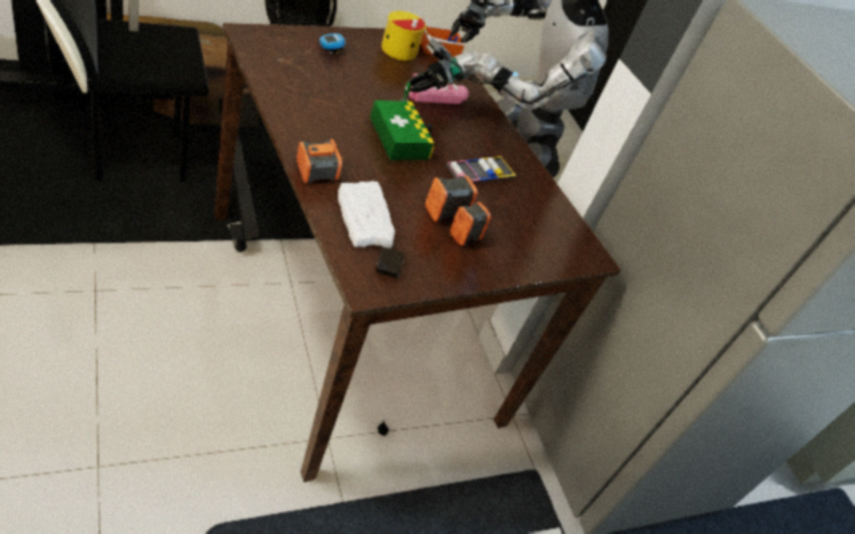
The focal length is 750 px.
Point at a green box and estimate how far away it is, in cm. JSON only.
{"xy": [398, 143], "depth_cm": 189.2}
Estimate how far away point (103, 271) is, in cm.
236.2
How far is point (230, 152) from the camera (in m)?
2.44
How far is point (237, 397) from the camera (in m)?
2.18
